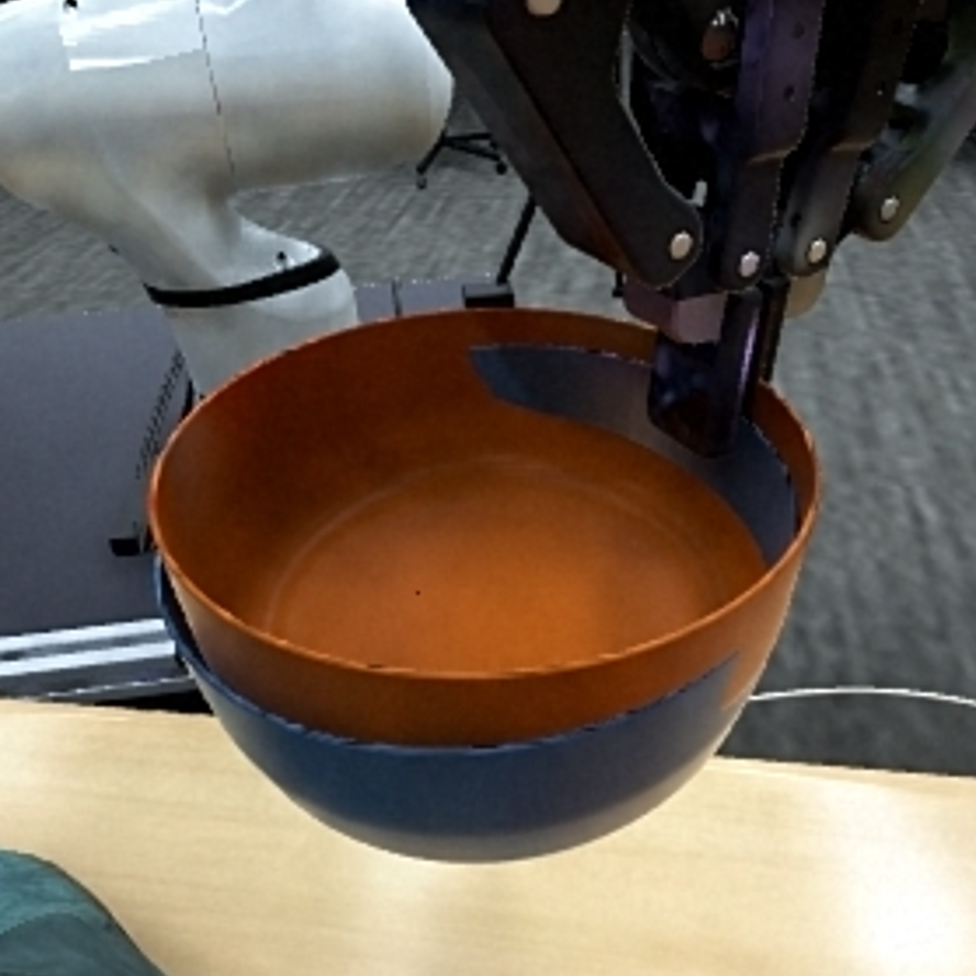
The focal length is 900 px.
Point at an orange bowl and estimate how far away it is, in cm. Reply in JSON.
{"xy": [337, 456], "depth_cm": 21.7}
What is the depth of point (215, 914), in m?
0.276
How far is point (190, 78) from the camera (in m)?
0.441
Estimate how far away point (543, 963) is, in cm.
26.0
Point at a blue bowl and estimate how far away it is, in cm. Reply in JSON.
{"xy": [453, 823], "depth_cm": 13.7}
